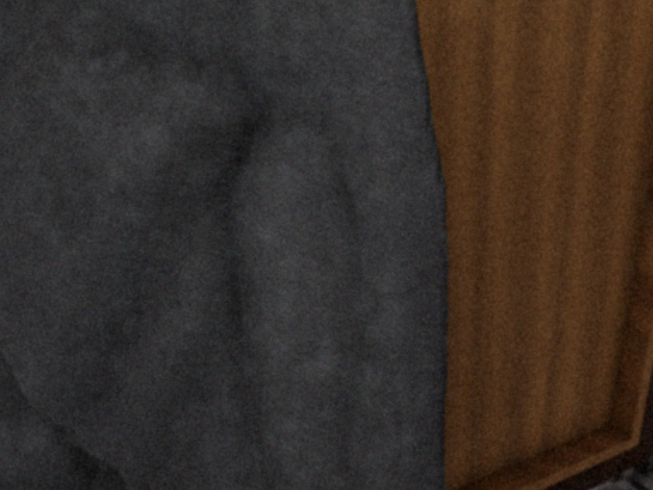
Q: How far into the scene is the point at [556, 476], counting from the camera? Reply in plain English.
A: Roughly 316 mm from the viewpoint.
Q: How far into the scene is the point at [248, 161], counting from the camera? Reply in plain English.
A: Roughly 84 mm from the viewpoint.
Q: How far into the scene is the point at [21, 403], counting from the camera? Reply in plain English.
A: Roughly 166 mm from the viewpoint.
Q: How far into the scene is the point at [331, 333], counting from the camera? Reply in plain English.
A: Roughly 84 mm from the viewpoint.
Q: How far into the scene is the point at [158, 262], counting from the camera? Reply in plain English.
A: Roughly 109 mm from the viewpoint.
Q: How far into the scene is the point at [476, 135], counting from the camera? Reply in plain English.
A: Roughly 243 mm from the viewpoint.
Q: For this image, determine the depth of the point at [425, 175]. Reply in plain English.
A: 79 mm or so.
Q: How far is it from the point at [425, 175] over to the point at [556, 476]? Reply in plain English.
A: It's about 302 mm.
